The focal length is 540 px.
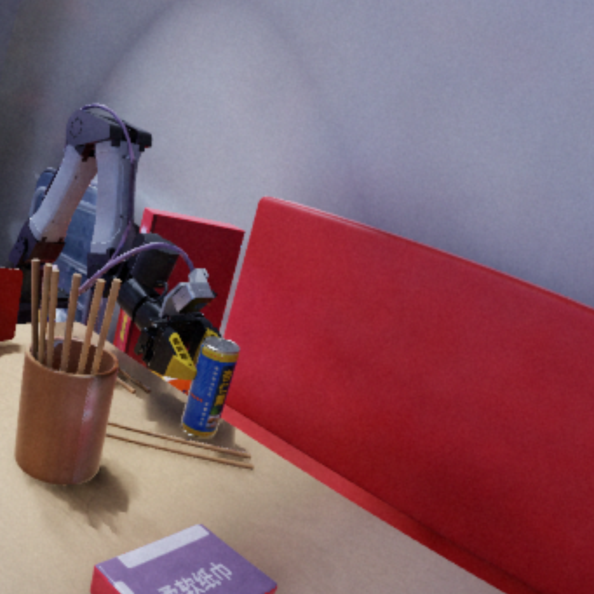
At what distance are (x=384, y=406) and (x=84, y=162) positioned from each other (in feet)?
2.80

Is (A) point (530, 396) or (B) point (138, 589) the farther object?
(A) point (530, 396)

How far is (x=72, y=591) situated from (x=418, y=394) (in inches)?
37.47

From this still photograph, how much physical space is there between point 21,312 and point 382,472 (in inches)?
35.49

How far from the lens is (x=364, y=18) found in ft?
4.68

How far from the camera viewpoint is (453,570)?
0.56 m

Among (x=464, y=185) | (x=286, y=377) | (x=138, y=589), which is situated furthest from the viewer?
(x=286, y=377)

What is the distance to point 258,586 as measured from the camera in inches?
16.01

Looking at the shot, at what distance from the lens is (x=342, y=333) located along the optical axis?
1312 mm

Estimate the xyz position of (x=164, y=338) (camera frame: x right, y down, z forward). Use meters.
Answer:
(-0.171, 0.054, 0.678)

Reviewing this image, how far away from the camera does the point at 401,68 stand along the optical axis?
1.38m

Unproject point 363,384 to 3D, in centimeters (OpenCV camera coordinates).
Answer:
(16.2, 20.8, 128.0)

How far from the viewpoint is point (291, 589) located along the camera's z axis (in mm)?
463

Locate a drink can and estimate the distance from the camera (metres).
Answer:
[213,359], 0.668 metres

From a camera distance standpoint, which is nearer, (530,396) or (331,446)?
(530,396)

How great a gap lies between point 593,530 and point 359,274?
2.629ft

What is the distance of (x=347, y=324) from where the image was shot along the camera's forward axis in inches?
51.35

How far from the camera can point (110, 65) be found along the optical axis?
208.2 cm
